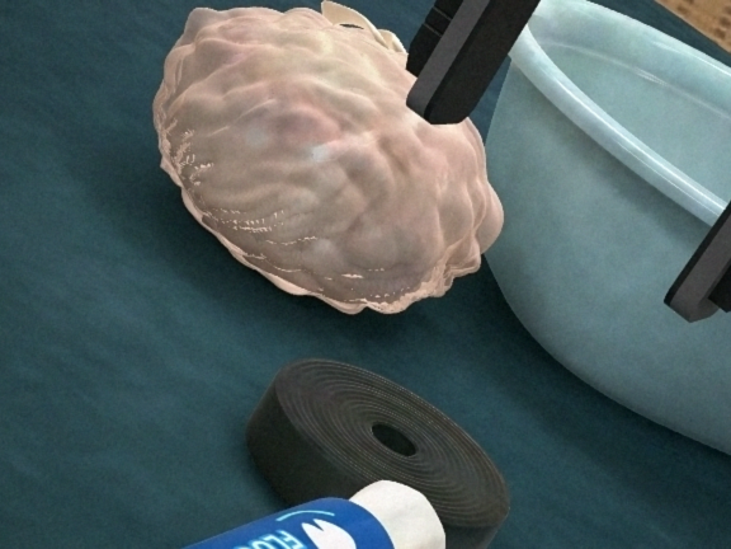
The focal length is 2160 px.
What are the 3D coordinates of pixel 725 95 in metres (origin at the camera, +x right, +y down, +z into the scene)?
(0.163, -0.081, 0.972)

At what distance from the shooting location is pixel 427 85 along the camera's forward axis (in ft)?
1.50

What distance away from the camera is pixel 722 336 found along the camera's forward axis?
77.8 cm

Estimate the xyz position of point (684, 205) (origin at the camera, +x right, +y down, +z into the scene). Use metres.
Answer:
(0.111, -0.024, 0.749)

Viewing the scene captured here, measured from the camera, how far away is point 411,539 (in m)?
0.55

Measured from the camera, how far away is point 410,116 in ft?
2.37

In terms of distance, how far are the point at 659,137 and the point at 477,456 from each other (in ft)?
1.16

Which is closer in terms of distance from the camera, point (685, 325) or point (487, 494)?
point (487, 494)

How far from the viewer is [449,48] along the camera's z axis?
1.487ft

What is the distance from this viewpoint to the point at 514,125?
2.718 feet

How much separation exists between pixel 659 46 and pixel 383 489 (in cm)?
44.5

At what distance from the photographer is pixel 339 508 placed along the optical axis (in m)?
0.53

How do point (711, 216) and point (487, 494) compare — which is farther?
point (711, 216)

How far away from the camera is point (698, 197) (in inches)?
29.44

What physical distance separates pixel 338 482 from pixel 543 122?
251mm

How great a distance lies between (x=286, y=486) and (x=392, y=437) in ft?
0.16

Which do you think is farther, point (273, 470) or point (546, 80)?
point (546, 80)
